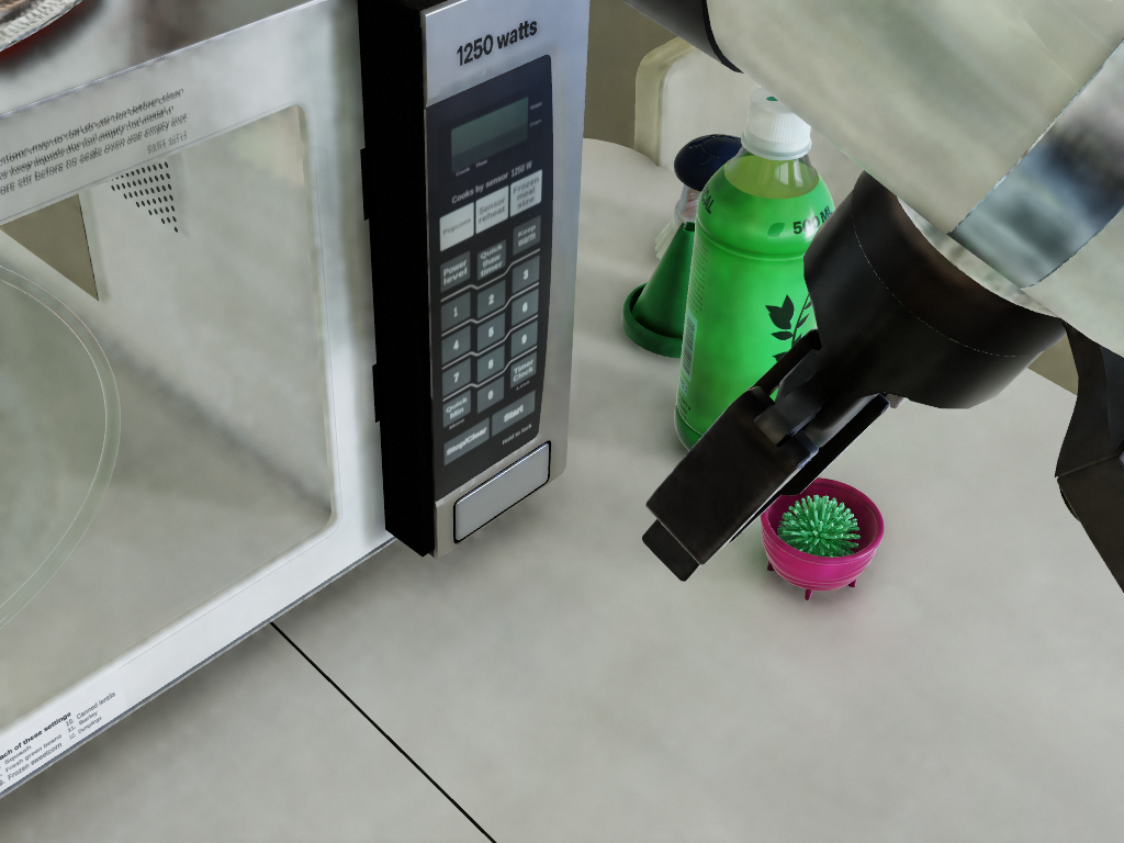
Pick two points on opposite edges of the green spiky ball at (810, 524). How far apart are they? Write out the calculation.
Physical span ≈ 3.8 cm
Endpoints: (779, 521), (857, 530)
Span in the image = √((857 - 779)² + (530 - 521)²) = 79 px
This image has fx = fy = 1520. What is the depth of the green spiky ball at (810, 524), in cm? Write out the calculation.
Depth = focal length × physical span / span in the image = 1520 × 3.8 / 79 = 73.1 cm
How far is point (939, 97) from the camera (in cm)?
27.1
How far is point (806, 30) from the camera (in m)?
0.278
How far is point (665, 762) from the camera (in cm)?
65.9
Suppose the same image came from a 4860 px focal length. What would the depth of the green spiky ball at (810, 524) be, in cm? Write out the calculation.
Depth = focal length × physical span / span in the image = 4860 × 3.8 / 79 = 233.8 cm
